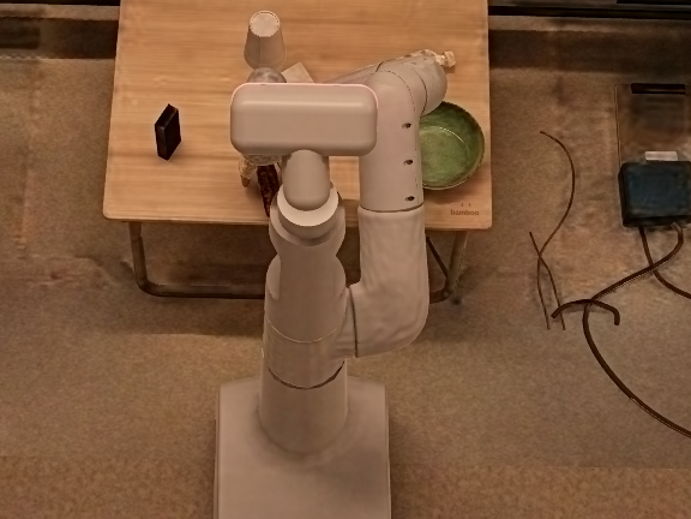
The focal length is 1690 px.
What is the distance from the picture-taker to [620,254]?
396.6 centimetres

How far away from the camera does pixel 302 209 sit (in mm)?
2547

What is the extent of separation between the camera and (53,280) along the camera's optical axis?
387.6 cm

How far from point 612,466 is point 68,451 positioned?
1.20 meters

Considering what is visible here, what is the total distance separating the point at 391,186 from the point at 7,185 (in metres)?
1.38

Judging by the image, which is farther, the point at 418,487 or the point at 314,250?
the point at 418,487

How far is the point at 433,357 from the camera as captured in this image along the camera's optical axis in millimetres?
3842

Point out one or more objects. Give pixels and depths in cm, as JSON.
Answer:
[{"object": "cup", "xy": [271, 48], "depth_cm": 353.6}, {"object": "black eraser", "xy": [169, 138], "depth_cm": 344.6}]

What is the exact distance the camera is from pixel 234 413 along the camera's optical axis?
136.59 inches

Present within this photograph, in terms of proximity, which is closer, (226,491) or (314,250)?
(314,250)

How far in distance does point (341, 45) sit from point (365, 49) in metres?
0.05

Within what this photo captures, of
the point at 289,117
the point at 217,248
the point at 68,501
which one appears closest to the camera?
the point at 289,117

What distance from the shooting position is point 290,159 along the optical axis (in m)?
2.53

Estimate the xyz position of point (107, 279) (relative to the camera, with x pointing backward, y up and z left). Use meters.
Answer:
(-3.883, -0.046, 0.547)

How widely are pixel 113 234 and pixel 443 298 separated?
0.78 meters

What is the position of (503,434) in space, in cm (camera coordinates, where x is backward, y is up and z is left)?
(-377.6, -38.9, -35.1)

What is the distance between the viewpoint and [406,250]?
293.9cm

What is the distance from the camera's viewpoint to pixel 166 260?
12.824ft
